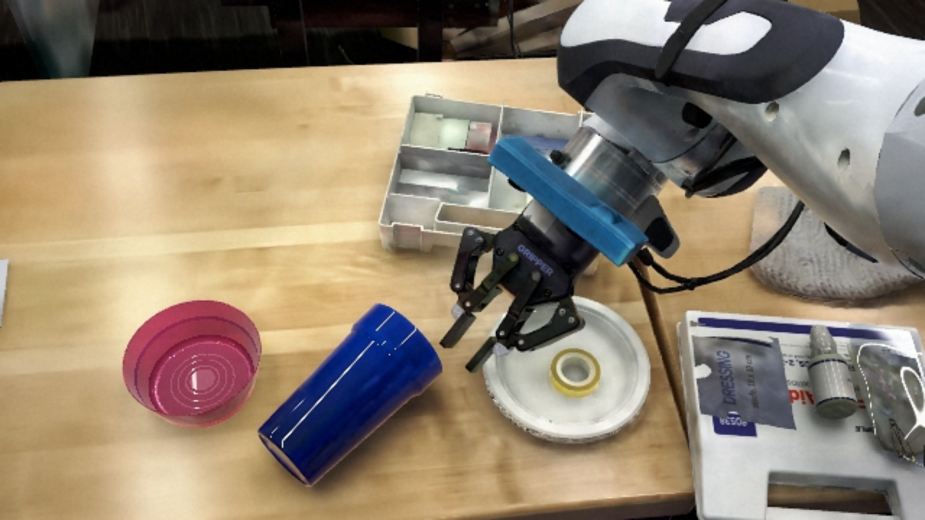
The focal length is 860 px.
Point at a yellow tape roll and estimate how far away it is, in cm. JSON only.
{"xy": [571, 354], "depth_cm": 79.4}
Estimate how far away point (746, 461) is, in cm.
73.7
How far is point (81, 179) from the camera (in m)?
0.941
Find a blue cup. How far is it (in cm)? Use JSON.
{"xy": [395, 357], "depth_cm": 72.4}
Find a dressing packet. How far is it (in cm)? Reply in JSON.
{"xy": [760, 389], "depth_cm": 77.4}
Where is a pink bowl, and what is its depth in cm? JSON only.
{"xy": [174, 367], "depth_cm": 79.5}
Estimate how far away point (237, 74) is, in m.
1.059
